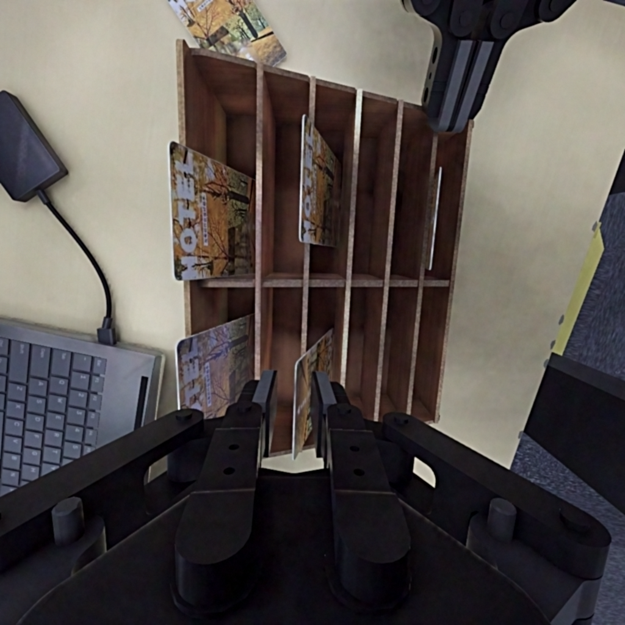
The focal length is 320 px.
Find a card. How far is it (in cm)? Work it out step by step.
Location: (213, 240)
Opposite edges: (211, 159), (216, 277)
Apparent size = sqrt((216 - 211)^2 + (277 - 159)^2) = 118 px
Physical size ≈ 5.4 cm
Distance from the camera = focal length * physical size / apparent size = 320 * 5.4 / 118 = 14.6 cm
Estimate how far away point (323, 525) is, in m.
0.065
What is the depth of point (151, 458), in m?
0.087
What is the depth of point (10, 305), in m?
0.290
